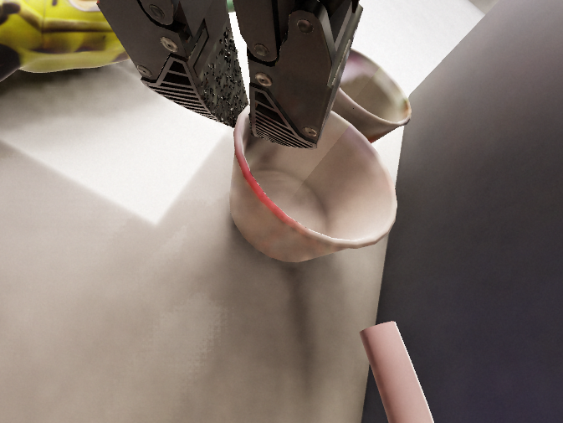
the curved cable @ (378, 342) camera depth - 0.08 meters
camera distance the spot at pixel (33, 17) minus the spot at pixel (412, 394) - 0.05 meters
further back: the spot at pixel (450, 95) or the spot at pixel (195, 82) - the spot at pixel (450, 95)
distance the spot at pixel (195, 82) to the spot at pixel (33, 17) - 0.09 meters
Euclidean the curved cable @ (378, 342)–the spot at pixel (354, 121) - 0.17 meters
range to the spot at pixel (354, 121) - 0.21 meters
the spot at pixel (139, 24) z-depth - 0.08 meters
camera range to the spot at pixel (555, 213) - 0.11 meters
